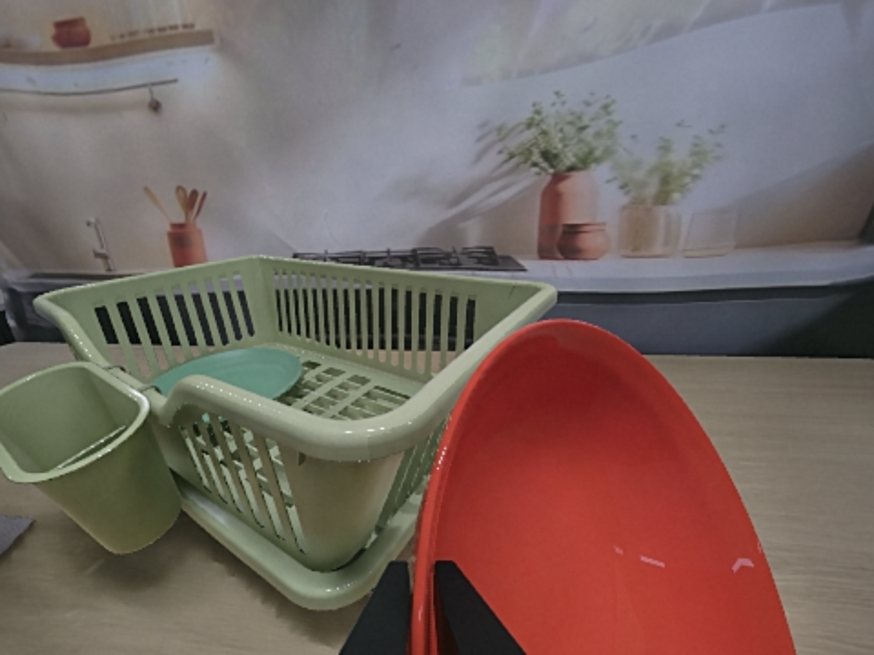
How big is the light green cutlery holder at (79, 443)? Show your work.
Real span ≈ 15.3 cm
Opposite edges: (11, 382), (181, 502)
Span in pixels = √((181 − 11)² + (502 − 382)²) = 208 px
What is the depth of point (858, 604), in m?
0.249
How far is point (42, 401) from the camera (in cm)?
28.0
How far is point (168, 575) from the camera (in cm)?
29.0
